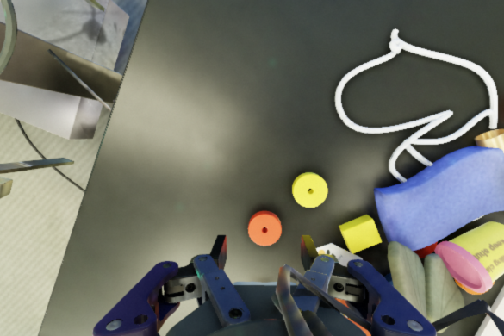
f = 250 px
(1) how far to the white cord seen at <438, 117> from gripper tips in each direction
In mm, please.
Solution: 167 mm right, then 106 mm up, then 47 mm forward
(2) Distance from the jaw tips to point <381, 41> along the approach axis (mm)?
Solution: around 55 mm
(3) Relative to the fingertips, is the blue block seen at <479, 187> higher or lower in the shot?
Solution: higher
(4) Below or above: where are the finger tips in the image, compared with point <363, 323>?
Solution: above
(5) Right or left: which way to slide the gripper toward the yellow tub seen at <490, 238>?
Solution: right
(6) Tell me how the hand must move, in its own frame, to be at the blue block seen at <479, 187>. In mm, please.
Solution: 200 mm right, then 42 mm up, then 30 mm forward
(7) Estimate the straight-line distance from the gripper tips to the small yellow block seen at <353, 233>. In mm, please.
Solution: around 97 mm
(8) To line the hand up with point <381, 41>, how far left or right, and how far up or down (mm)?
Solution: 110 mm right, then 175 mm up
